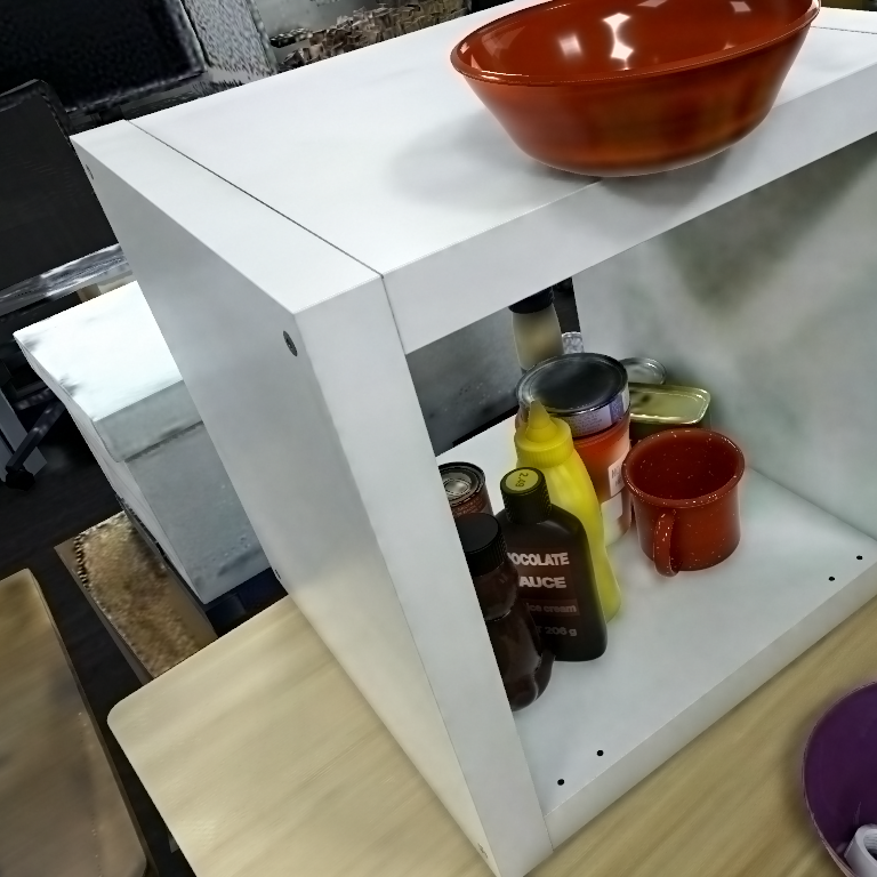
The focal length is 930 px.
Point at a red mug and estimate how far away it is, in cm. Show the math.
Pixel: (698, 464)
Edges: (672, 429), (710, 567)
Span in the image = sqrt((710 - 672)^2 + (567 - 429)^2) = 143 px
True span ≈ 11.4 cm
Depth = focal length * true span / span in the image = 930 * 11.4 / 143 = 74.1 cm
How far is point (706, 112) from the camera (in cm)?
36.5
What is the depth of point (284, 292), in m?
0.36
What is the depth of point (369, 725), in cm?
70.3
